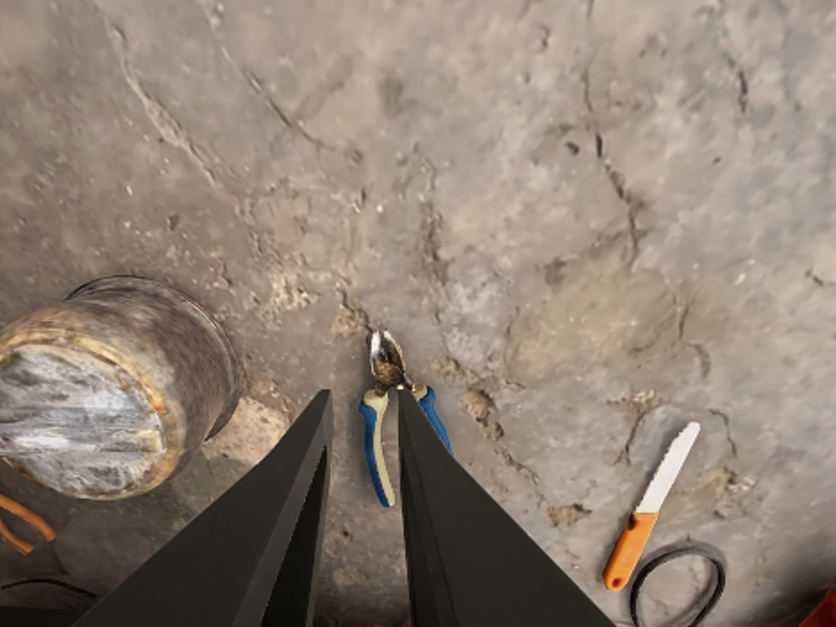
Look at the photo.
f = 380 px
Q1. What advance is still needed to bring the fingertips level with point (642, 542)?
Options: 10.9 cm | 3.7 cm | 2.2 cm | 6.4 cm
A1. 10.9 cm

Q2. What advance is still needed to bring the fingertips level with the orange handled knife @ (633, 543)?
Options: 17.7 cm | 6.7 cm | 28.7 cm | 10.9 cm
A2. 10.9 cm

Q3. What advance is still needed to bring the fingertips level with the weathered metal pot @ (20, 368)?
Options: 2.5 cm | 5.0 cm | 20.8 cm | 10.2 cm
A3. 10.2 cm

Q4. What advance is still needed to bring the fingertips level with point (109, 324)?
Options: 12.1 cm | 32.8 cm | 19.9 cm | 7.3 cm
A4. 12.1 cm

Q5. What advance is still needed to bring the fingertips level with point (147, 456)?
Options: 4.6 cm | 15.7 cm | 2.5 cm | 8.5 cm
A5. 8.5 cm

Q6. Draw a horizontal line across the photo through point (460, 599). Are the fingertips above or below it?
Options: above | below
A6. above

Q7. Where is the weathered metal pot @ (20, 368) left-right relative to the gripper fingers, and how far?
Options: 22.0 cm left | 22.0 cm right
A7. 22.0 cm left

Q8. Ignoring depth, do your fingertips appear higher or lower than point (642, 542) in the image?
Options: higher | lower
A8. higher

